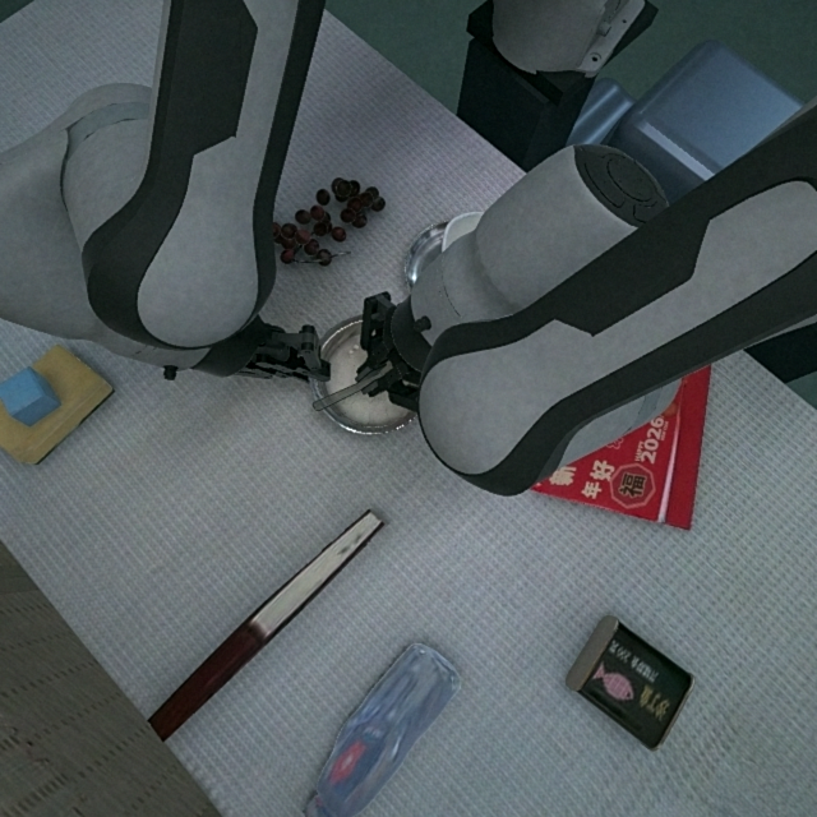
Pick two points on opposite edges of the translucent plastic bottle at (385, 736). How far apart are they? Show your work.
Real size ≈ 6.0 cm
Edge pixels: (355, 713), (408, 754)
Size in the image = √((408 - 355)² + (754 - 713)²) = 67 px
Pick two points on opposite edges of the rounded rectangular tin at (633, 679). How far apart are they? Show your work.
Real size ≈ 8.2 cm
Edge pixels: (606, 716), (656, 648)
Size in the image = √((656 - 606)² + (716 - 648)²) = 84 px
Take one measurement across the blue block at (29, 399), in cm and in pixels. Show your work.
Real size ≈ 5.0 cm
Edge pixels: (15, 375), (41, 418)
Size in the image = √((41 - 15)² + (418 - 375)²) = 50 px
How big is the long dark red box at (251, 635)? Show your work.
Real size ≈ 28.9 cm
Edge pixels: (154, 730), (378, 513)
Size in the image = √((378 - 154)² + (730 - 513)²) = 312 px
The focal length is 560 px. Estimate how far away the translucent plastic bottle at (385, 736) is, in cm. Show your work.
Depth = focal length × real size / size in the image = 560 × 6.0 / 67 = 50.1 cm
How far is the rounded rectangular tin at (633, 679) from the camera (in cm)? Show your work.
Depth = focal length × real size / size in the image = 560 × 8.2 / 84 = 54.7 cm
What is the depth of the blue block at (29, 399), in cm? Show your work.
Depth = focal length × real size / size in the image = 560 × 5.0 / 50 = 56.0 cm
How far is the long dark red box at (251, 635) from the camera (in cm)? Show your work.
Depth = focal length × real size / size in the image = 560 × 28.9 / 312 = 51.9 cm
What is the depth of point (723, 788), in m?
0.559
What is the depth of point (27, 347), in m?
0.634
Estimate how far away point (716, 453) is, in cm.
64.3
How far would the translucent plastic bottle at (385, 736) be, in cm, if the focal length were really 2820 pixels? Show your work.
Depth = focal length × real size / size in the image = 2820 × 6.0 / 67 = 252.5 cm
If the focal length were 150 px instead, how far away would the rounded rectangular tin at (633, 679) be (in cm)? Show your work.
Depth = focal length × real size / size in the image = 150 × 8.2 / 84 = 14.6 cm
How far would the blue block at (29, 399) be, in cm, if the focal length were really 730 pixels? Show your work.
Depth = focal length × real size / size in the image = 730 × 5.0 / 50 = 73.0 cm
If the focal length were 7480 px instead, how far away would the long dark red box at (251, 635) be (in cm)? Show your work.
Depth = focal length × real size / size in the image = 7480 × 28.9 / 312 = 692.9 cm
